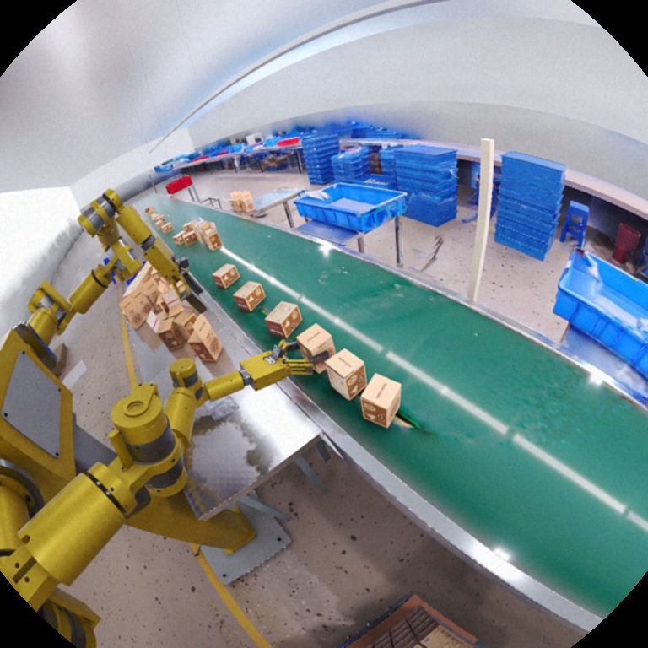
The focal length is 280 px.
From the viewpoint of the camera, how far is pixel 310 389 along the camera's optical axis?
2.592 feet

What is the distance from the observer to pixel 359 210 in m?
1.678

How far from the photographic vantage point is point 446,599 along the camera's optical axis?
2.275 ft

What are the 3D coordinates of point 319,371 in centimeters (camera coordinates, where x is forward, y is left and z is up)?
(80.3, 1.3, -13.8)

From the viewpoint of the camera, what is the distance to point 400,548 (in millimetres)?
931

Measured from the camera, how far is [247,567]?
3.059ft

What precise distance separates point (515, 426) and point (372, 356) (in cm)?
46.6

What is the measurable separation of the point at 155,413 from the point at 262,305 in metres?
0.868

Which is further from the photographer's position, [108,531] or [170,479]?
[170,479]

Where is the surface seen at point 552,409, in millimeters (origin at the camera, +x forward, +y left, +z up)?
(560, -620, -233)

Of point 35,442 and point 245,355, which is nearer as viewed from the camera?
point 35,442

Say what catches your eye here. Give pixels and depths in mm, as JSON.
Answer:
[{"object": "blue crate", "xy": [327, 202], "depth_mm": 1871}, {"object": "closed tan box", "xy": [288, 315], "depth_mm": 941}]

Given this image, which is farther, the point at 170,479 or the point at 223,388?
the point at 223,388

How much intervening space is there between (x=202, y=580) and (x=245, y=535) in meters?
0.403

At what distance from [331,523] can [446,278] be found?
2.018m

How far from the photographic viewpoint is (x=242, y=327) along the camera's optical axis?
1052mm

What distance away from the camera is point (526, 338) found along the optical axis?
746mm

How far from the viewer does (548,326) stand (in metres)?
1.613
